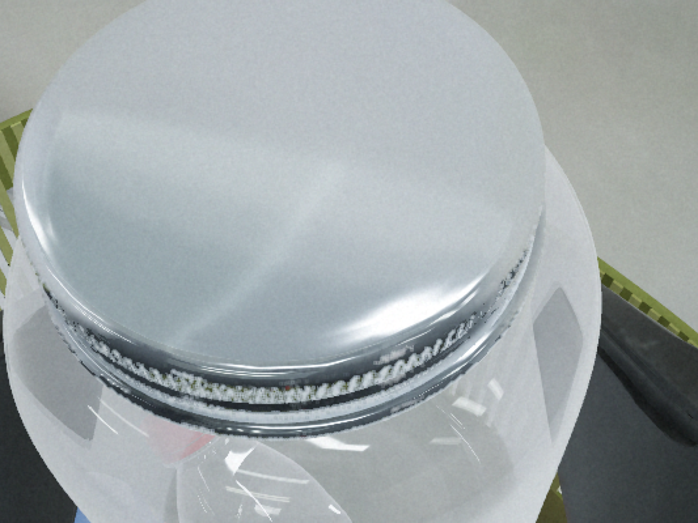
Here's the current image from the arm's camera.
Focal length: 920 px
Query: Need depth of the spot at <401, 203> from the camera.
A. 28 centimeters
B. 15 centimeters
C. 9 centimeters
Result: C. 9 centimeters
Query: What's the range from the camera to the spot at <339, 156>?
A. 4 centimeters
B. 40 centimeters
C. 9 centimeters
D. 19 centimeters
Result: C. 9 centimeters
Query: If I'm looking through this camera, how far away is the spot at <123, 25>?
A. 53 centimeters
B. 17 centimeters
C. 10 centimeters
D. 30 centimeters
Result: C. 10 centimeters
